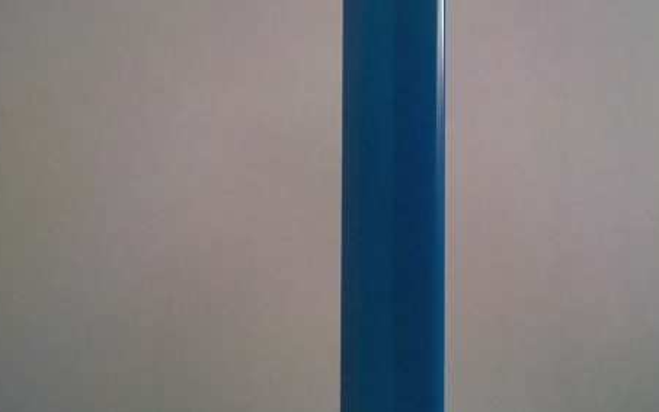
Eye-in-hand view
Input: What's the range from the camera to the spot at (460,390) (millimeters)?
Output: 510 mm
Input: Where along the depth axis is the spot at (168,387), counting from the camera (millimeters)?
Output: 512 mm
Input: Camera distance of the spot at (502,230) (millimeters)?
Output: 511 mm
Input: Length of the straight line joining the spot at (168,387) and the spot at (618,383) (millimeters)?
Output: 215 mm
Input: How much distance separates the camera from the spot at (570,37) (millimeters)?
Output: 512 mm
